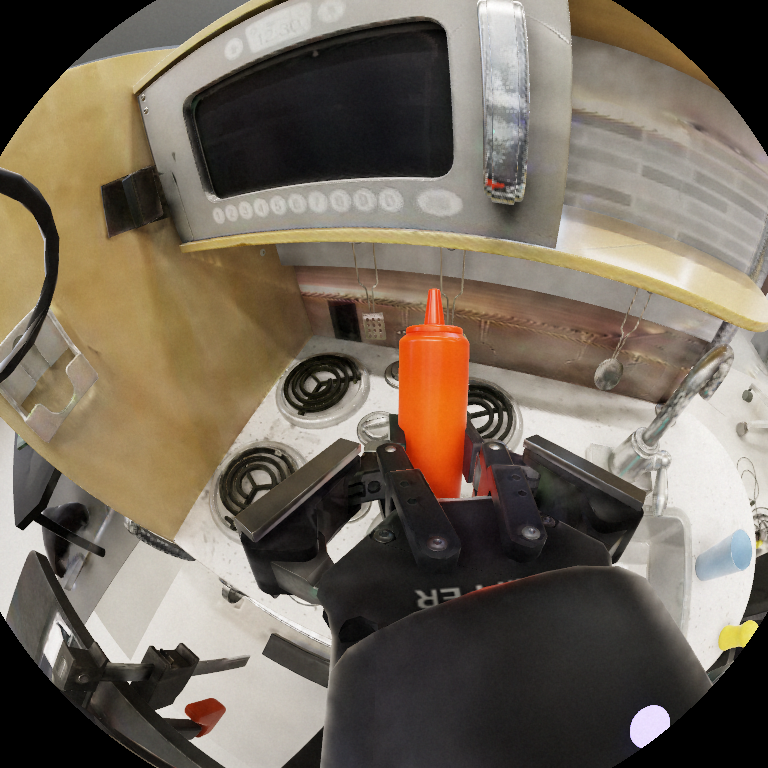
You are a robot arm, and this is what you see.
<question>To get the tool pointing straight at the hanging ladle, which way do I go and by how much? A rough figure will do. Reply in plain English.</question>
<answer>Jog 24 cm right and 1 cm up.</answer>
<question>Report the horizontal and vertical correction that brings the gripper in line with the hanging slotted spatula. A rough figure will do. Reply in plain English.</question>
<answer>3 cm left and 4 cm up, roughly.</answer>
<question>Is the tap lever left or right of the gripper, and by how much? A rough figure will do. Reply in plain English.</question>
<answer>28 cm right, roughly.</answer>
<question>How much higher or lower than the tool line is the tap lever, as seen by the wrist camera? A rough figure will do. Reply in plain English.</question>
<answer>Roughly 11 cm down.</answer>
